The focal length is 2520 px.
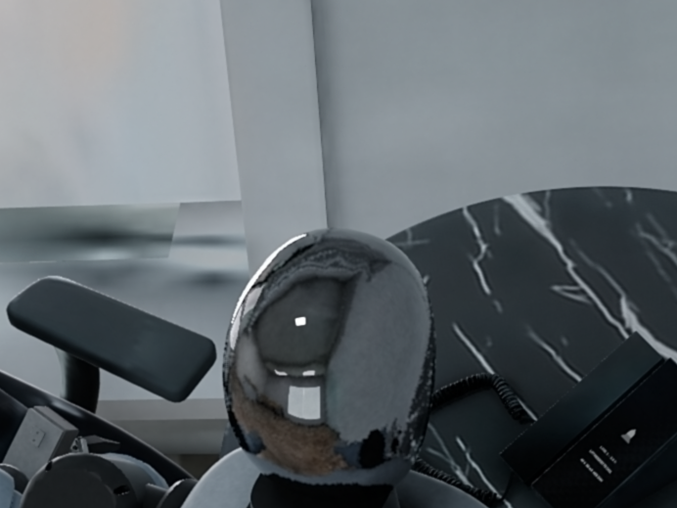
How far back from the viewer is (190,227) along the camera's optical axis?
3636 millimetres

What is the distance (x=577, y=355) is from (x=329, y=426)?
42.75 inches

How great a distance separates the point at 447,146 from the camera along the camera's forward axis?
10.280 ft

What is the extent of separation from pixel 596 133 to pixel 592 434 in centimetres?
64.2

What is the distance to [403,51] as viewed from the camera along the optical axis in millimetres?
3020

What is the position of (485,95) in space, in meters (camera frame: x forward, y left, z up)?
(3.068, -0.179, 0.192)

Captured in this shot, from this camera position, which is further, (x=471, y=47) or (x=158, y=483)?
(x=471, y=47)

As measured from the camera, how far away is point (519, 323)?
274.5 centimetres

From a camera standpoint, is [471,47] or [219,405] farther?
[219,405]

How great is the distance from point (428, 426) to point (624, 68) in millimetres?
603

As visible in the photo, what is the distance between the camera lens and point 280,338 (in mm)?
1644

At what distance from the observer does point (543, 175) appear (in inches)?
124.64

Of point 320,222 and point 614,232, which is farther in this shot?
point 320,222

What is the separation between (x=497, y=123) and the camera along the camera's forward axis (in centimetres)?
310.3

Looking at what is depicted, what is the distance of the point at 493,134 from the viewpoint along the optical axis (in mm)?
3116

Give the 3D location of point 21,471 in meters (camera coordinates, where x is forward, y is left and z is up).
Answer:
(2.251, 0.284, -0.195)

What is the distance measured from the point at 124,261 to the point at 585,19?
2.982 ft

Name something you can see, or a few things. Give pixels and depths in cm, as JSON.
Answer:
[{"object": "black phone cord", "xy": [481, 384], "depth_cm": 267.5}, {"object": "black desk phone", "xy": [599, 490], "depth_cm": 253.0}]
